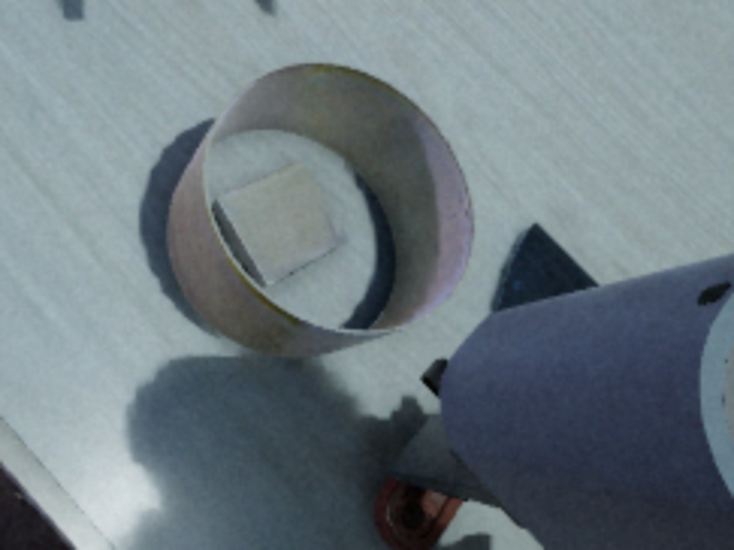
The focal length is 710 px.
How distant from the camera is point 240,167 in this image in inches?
12.79

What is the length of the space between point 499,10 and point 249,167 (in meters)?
0.21

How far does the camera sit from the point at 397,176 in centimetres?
33.7

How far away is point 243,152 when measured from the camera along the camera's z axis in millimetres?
328

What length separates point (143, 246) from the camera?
29.3cm

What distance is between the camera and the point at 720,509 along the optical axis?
0.362 ft

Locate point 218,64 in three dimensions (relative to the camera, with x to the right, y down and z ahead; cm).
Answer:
(-7.4, -10.5, 33.5)

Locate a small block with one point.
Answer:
(261, 228)

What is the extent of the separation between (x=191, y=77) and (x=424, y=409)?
188 mm

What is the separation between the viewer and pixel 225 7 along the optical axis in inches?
13.63

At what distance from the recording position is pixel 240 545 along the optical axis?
0.28m

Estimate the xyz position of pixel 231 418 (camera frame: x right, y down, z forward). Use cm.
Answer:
(-5.7, 5.7, 29.2)

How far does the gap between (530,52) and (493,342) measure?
1.036 feet

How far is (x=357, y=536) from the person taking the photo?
305 millimetres

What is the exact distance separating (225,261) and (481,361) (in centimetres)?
11.2
